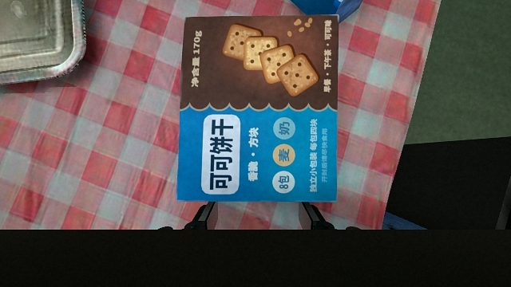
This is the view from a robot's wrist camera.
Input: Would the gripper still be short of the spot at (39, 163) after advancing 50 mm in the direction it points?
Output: no
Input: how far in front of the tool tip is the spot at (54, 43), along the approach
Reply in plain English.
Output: The spot at (54, 43) lies ahead of the gripper tips, along the gripper axis, by 58 mm.
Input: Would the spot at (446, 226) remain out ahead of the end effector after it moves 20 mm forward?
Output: yes
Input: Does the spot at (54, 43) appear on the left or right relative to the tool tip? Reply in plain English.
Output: In the photo, the spot at (54, 43) is found to the left of the gripper.
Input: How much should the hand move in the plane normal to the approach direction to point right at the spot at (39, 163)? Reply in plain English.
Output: To center the spot at (39, 163) on the tool axis, the gripper moves 244 mm left and 36 mm up.
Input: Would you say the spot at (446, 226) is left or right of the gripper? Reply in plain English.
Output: From the hand's current position, the spot at (446, 226) is to the right.
